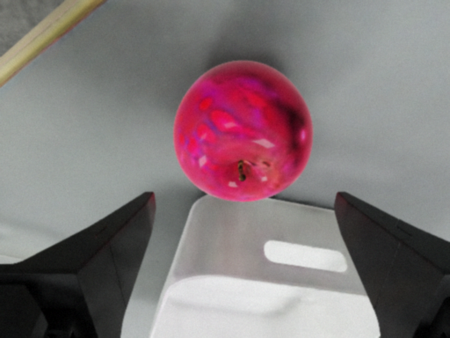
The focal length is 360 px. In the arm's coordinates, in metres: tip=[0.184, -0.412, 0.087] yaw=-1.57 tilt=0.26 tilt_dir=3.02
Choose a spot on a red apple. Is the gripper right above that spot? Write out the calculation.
Red apple: pixel (258, 135)
Going straight down, the gripper lands at: (244, 158)
Offset right in the image ≈ 0.007 m
Offset up in the image ≈ 0.016 m
Image right, in the arm's axes = (cos(yaw), sin(yaw)) = (cos(-1.57), sin(-1.57)) = (0.001, -1.000)
Image up, in the arm's axes = (-sin(yaw), cos(yaw)) = (1.000, 0.001)
Move = offset right * image right + offset up * image up = 0.007 * (0.001, -1.000) + 0.016 * (1.000, 0.001) = (0.016, -0.007) m
New position = tip + move = (0.184, -0.412) + (0.016, -0.007) = (0.200, -0.419) m
Distance to move = sqrt(0.016^2 + (-0.007)^2) = 0.017 m
Lined up (within 0.02 m)? 0.017 < 0.02, so yes
